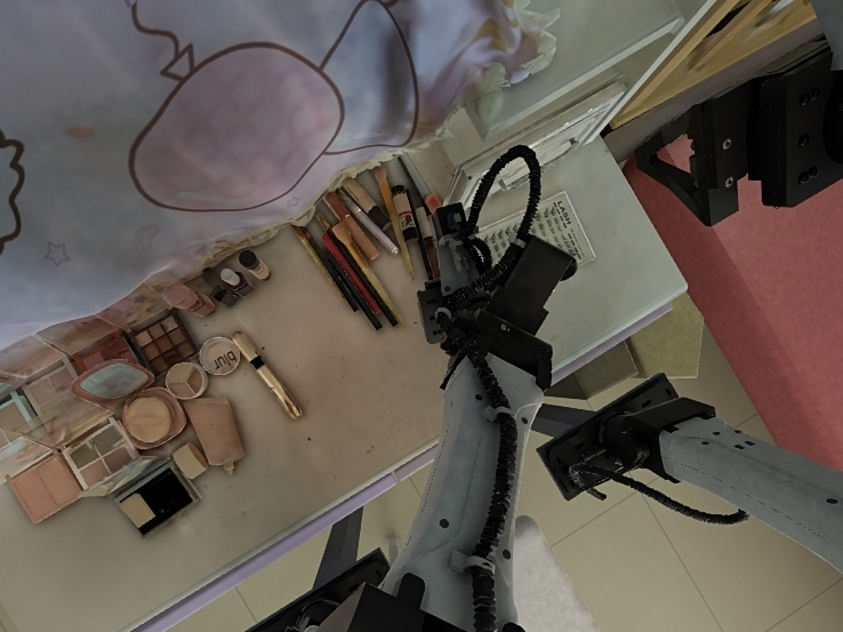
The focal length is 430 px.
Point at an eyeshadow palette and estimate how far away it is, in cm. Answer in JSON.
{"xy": [106, 460], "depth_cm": 55.1}
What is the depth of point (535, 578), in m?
0.872
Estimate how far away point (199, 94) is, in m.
0.302
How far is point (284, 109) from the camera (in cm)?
37.6
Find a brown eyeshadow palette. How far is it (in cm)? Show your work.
Position in the image: (167, 352)
Edges: (134, 345), (173, 308)
Size in pixels = sqrt((173 - 134)^2 + (345 - 308)^2) = 54 px
Actual size ≈ 6.8 cm
Depth = focal length * actual size / size in pixels = 430 * 6.8 / 54 = 54.1 cm
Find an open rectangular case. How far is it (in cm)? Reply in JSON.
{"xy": [165, 494], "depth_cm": 55.4}
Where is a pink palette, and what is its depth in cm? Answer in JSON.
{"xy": [29, 487], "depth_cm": 54.2}
